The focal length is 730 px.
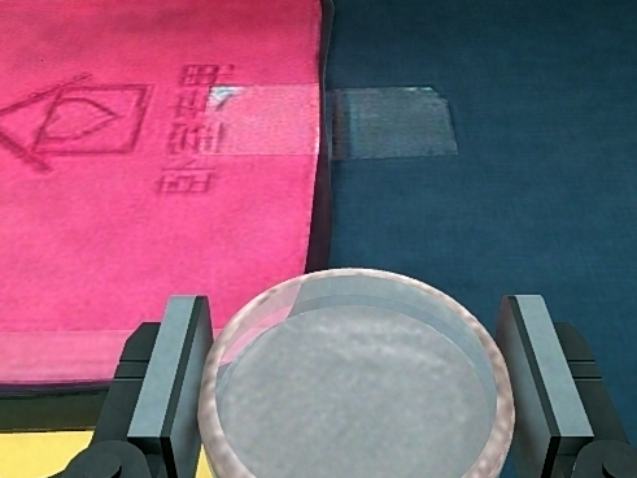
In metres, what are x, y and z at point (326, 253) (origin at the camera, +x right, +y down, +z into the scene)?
(0.003, 0.005, 0.260)

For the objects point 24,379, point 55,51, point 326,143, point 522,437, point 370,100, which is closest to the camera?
point 522,437

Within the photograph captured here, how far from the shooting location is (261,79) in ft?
1.140

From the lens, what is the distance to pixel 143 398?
0.119m

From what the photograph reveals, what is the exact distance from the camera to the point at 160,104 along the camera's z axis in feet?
1.096

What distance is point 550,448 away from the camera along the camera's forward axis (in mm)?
113

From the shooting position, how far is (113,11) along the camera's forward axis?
1.325 feet

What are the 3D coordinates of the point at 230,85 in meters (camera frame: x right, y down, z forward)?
(-0.041, -0.072, 0.345)

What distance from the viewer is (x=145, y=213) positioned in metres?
0.279

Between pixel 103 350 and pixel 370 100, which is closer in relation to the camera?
pixel 103 350

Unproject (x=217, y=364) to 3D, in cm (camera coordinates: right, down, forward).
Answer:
(-1.9, 2.4, 14.0)

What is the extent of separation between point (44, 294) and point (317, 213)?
9.9 centimetres

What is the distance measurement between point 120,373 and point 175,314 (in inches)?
0.57

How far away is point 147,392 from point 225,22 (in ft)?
1.001

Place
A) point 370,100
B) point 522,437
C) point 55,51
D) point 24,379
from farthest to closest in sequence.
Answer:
1. point 55,51
2. point 370,100
3. point 24,379
4. point 522,437

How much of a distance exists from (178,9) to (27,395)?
0.821ft

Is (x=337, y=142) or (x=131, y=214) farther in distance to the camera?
(x=337, y=142)

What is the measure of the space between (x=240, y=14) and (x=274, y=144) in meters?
0.122

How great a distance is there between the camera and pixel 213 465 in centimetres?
12.8

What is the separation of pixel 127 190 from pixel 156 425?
0.616 feet

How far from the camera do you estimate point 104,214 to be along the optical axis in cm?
27.9

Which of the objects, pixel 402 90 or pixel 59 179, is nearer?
pixel 59 179

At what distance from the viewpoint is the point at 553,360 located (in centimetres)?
12.5
